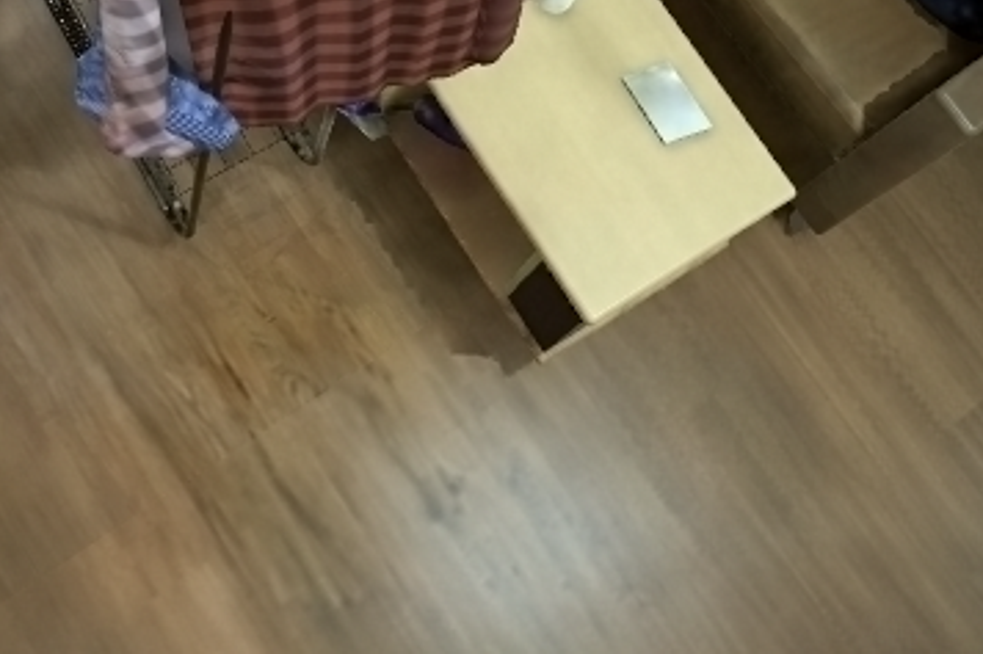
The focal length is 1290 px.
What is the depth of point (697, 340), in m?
2.758
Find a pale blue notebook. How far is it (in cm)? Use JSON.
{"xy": [658, 106], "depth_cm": 240.6}
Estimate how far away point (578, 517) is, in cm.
256.5
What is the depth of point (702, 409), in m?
2.704
